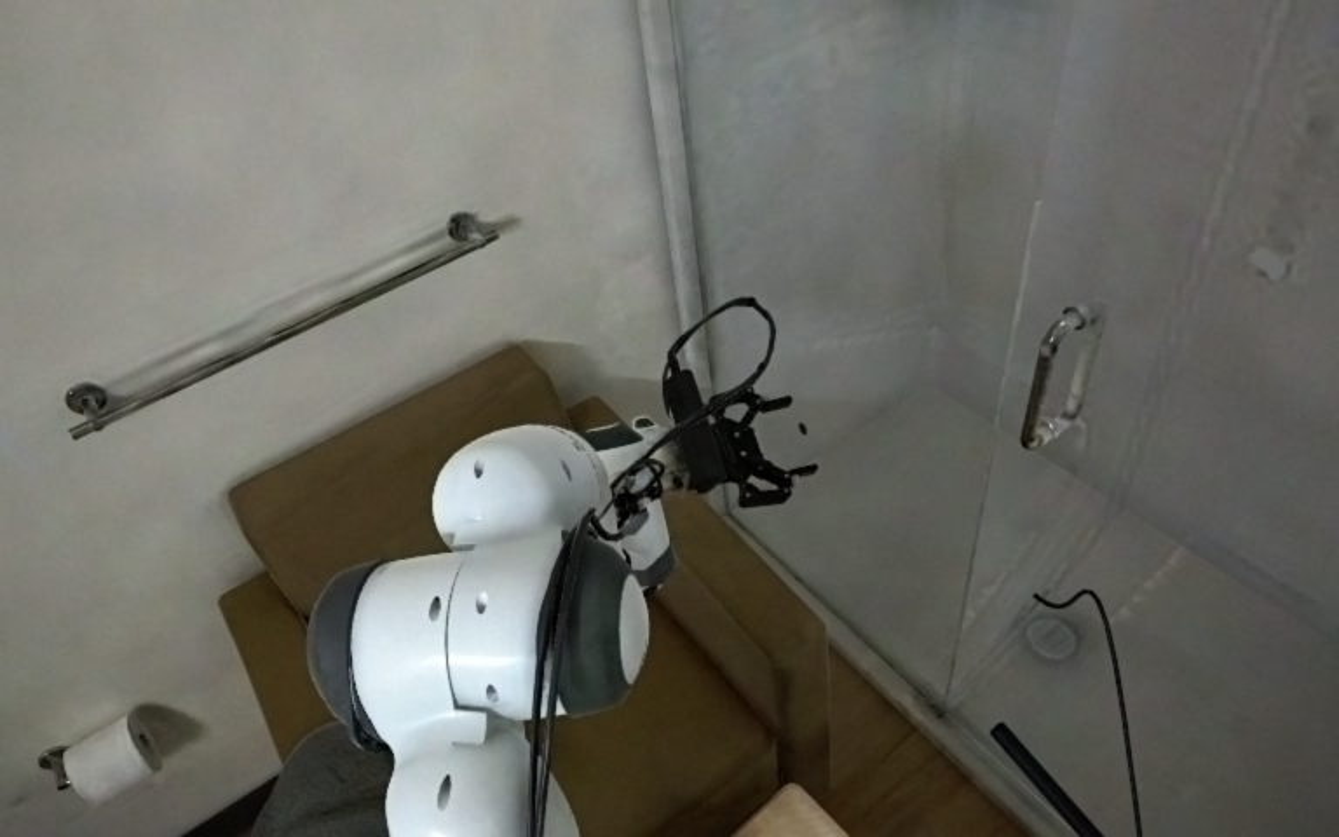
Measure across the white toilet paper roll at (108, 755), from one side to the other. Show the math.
Actual span ≈ 11.3 cm
Edges: (95, 734), (129, 789)
Span in pixels = √((129 - 95)² + (789 - 734)²) = 65 px
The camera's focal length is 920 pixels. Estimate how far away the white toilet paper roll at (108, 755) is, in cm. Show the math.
Distance = focal length · actual span / span in pixels = 920 · 11.3 / 65 = 159.9 cm
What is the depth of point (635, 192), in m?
1.740
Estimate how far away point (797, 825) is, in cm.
114.6
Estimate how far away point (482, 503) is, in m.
0.618
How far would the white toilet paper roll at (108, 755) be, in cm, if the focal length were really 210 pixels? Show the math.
Distance = focal length · actual span / span in pixels = 210 · 11.3 / 65 = 36.5 cm
